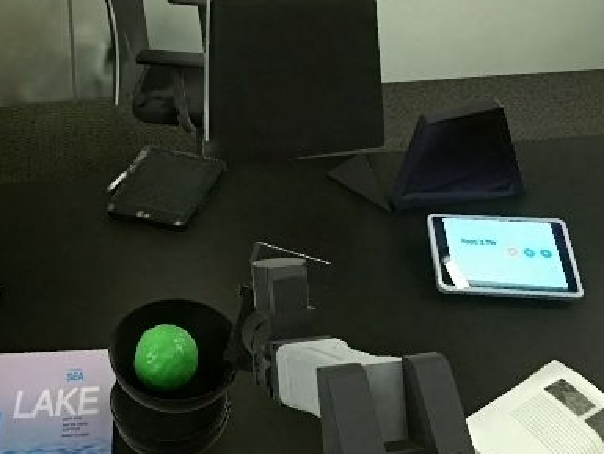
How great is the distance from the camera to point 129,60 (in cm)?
279.2

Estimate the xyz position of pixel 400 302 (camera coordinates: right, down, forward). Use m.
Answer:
(0.177, 0.135, 1.485)

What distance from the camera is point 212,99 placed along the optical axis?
204.6cm

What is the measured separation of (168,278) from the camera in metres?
1.488

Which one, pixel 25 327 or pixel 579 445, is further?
pixel 25 327

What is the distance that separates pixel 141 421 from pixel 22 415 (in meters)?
0.180

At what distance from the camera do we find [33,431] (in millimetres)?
1163

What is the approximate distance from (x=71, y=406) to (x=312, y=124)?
1112 mm

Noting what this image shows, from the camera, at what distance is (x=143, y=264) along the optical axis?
151.7cm

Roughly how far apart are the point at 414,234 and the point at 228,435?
2.142ft

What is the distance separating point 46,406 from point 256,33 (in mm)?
1117

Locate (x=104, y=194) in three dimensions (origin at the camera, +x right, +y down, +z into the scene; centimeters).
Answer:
(-41.7, -7.0, 171.0)

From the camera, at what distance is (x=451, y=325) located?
144.1 cm

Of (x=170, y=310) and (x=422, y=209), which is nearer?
(x=170, y=310)

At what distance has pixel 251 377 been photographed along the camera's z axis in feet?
4.247

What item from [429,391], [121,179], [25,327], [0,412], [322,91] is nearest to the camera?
[429,391]

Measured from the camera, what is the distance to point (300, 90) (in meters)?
2.072
